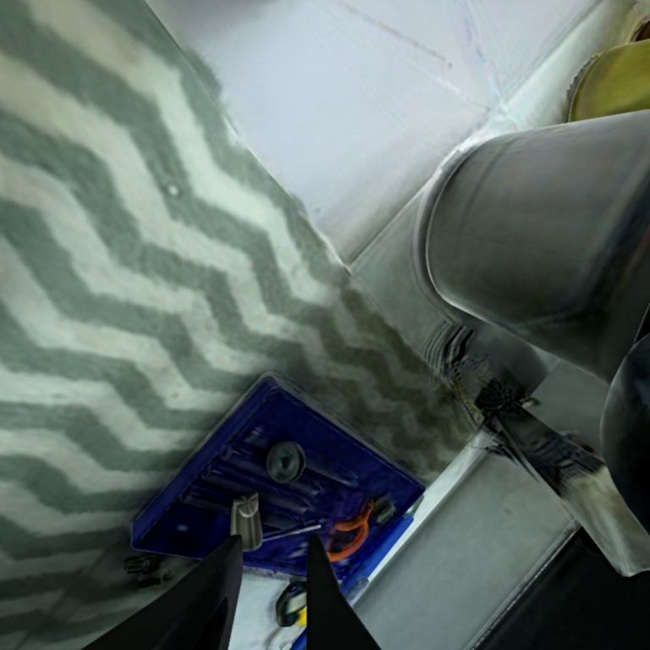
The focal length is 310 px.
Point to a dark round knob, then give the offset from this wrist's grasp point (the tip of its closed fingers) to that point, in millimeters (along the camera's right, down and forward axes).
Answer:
[278, 467], offset (1, -26, 1)

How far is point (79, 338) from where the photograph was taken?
0.251 ft

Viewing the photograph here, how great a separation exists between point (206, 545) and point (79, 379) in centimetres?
7.9

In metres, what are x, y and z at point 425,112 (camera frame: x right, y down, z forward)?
(0.033, -0.070, 0.103)

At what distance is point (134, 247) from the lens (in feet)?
0.245

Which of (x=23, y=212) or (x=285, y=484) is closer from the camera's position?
(x=23, y=212)

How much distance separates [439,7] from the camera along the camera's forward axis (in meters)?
0.092

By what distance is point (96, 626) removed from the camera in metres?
0.113

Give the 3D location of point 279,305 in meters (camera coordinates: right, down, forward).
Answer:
(-0.014, -0.006, 0.098)

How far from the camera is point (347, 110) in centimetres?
9.1

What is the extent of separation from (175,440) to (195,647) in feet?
0.165

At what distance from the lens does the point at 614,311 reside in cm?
7.1

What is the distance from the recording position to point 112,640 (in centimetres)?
5.2

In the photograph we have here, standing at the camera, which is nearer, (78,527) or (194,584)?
(194,584)

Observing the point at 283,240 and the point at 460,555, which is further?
the point at 460,555

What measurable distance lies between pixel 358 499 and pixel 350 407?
54 millimetres

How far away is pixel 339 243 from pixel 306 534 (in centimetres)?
12.9

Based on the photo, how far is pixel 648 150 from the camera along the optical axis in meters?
0.069
